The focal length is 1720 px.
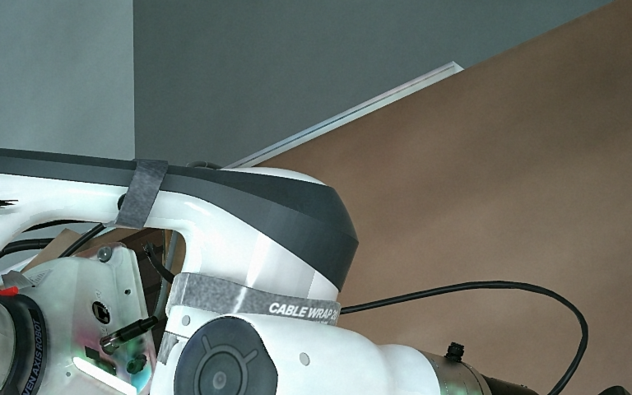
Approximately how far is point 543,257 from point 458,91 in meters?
0.192

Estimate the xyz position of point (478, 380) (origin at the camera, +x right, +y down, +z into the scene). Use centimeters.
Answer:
(9.6, 10.8, 101.4)

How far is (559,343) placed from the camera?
132.9cm

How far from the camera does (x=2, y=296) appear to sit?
153.4 centimetres

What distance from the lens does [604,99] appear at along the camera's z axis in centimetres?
138.7

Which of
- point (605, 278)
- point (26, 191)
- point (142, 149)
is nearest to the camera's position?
point (26, 191)

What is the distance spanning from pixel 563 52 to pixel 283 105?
4.331ft

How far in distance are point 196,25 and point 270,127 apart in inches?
11.98

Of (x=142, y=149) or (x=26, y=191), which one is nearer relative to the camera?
(x=26, y=191)

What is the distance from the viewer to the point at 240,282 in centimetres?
100.5

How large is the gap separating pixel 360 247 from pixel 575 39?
0.841 ft

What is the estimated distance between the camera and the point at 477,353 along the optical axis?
1374mm

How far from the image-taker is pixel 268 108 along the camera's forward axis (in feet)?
9.009

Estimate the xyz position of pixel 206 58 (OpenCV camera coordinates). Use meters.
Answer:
(-0.183, -0.233, 2.886)

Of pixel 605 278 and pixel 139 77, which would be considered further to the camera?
pixel 139 77

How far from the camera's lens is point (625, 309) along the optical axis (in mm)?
1302

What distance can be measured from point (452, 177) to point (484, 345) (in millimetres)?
160

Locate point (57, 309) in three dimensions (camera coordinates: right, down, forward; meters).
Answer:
(-0.232, 0.101, 1.547)

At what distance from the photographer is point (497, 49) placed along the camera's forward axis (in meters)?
2.488

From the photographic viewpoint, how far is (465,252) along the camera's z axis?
4.657 ft

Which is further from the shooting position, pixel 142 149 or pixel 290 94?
pixel 142 149

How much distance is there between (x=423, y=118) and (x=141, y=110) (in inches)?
58.86

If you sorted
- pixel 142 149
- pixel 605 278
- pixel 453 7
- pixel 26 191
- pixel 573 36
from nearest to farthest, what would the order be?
1. pixel 26 191
2. pixel 605 278
3. pixel 573 36
4. pixel 453 7
5. pixel 142 149
